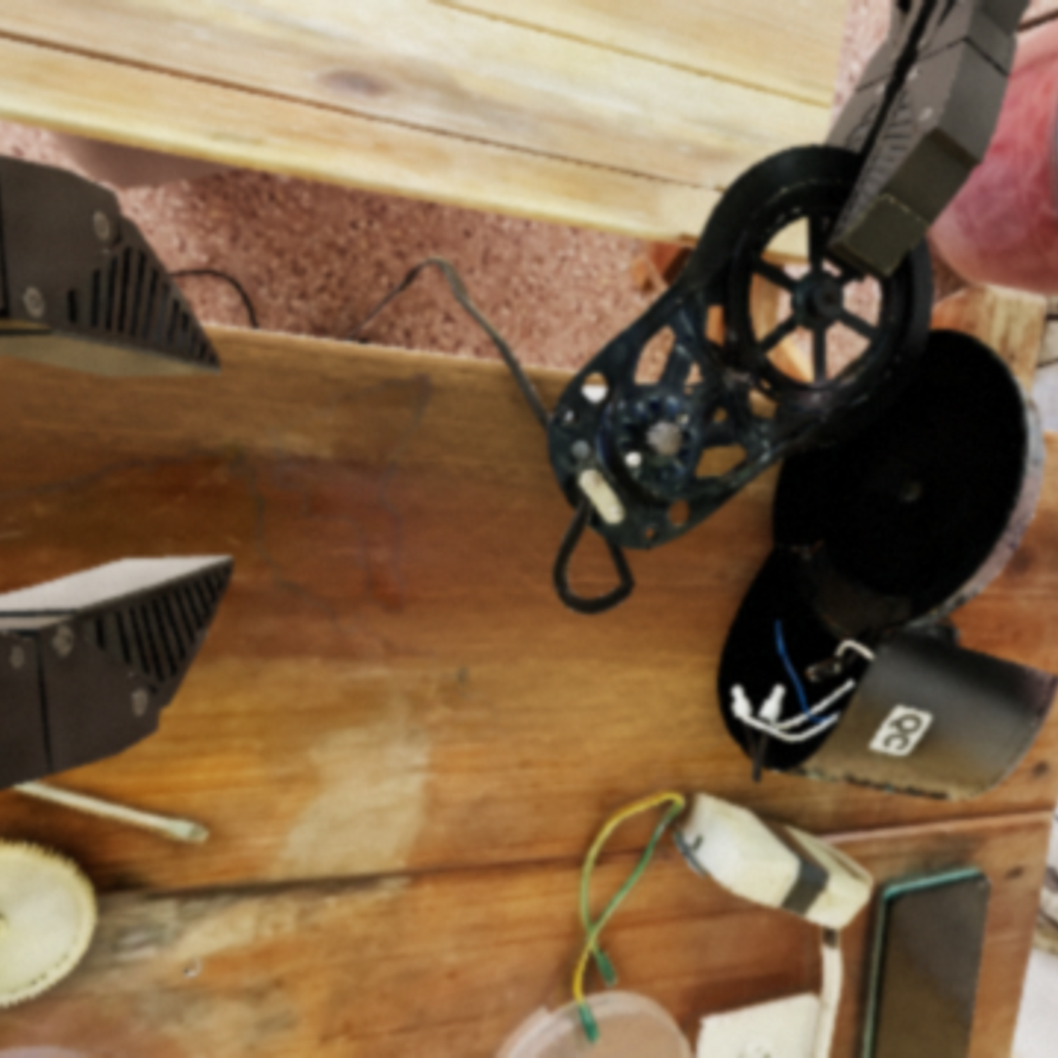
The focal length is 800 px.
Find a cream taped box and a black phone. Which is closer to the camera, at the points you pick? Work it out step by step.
Cream taped box: pixel (821, 874), depth ~ 38.4 cm
Black phone: pixel (909, 1015), depth ~ 48.1 cm
Compare the depths: 38.4 < 48.1
Closer to the camera: cream taped box
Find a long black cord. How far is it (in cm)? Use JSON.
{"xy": [586, 509], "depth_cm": 28.2}
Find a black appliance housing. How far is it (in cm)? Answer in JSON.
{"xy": [915, 721], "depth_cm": 33.3}
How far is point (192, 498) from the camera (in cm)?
31.1
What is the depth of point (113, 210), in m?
0.149
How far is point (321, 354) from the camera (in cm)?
31.8
